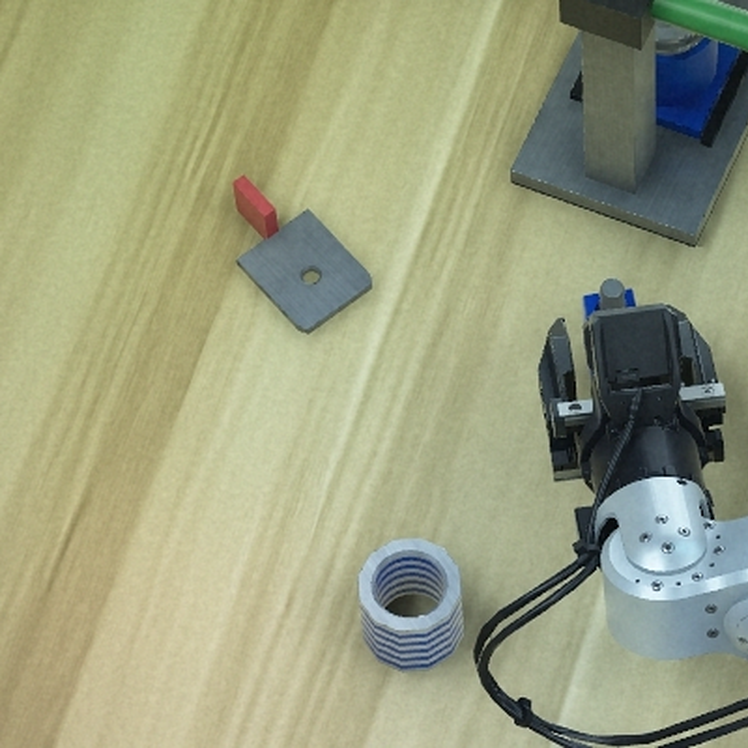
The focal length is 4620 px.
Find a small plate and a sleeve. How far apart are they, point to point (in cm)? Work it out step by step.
Small plate: at (305, 307), depth ≈ 219.3 cm
Sleeve: at (440, 625), depth ≈ 207.5 cm
Difference across the image ≈ 16.0 cm
Depth difference = 219.3 − 207.5 = 11.8 cm
Total distance = √(difference across the image² + depth difference²) = √(16.0² + 11.8²) = 19.9 cm
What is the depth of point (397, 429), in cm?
216.8
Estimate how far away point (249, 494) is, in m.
2.152
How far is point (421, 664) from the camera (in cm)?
210.1
